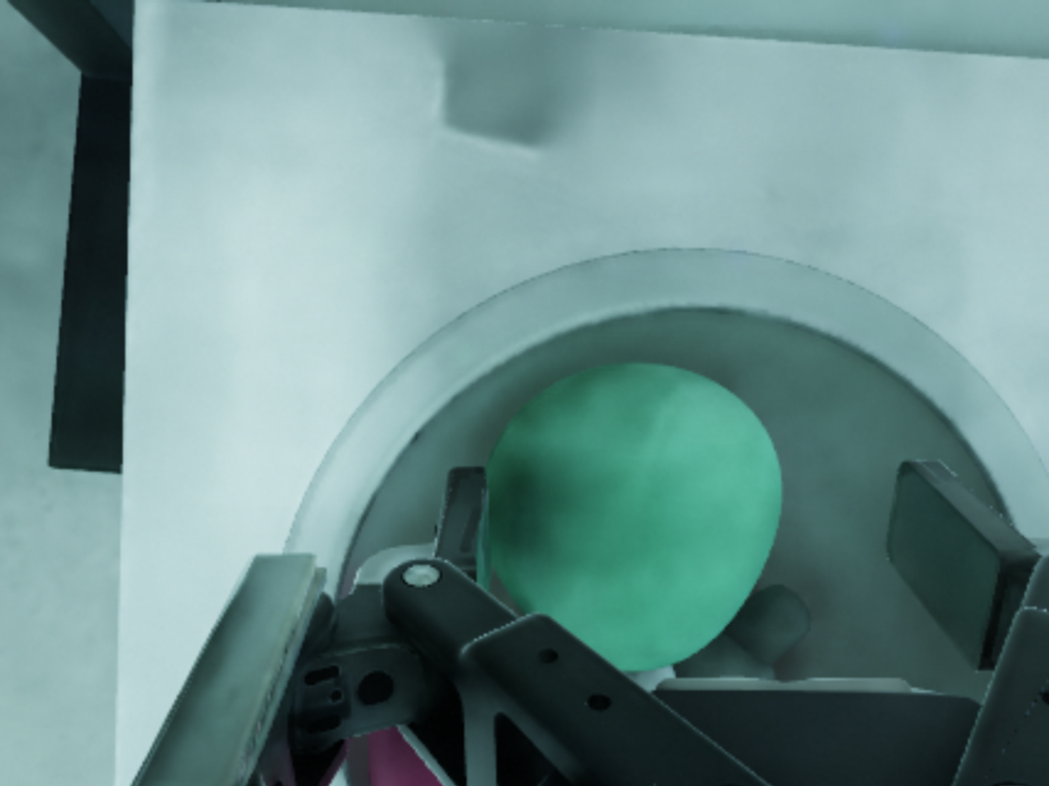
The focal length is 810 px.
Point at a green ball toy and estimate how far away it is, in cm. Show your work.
Location: (625, 499)
Endpoints: (503, 429), (758, 579)
Size in the image = √((758 - 503)² + (579 - 429)²) = 296 px
Actual size ≈ 5.9 cm
Distance = focal length × actual size / size in the image = 810 × 5.9 / 296 = 16.1 cm
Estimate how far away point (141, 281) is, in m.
0.152
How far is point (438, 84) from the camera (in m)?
0.155
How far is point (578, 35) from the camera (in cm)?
15.7
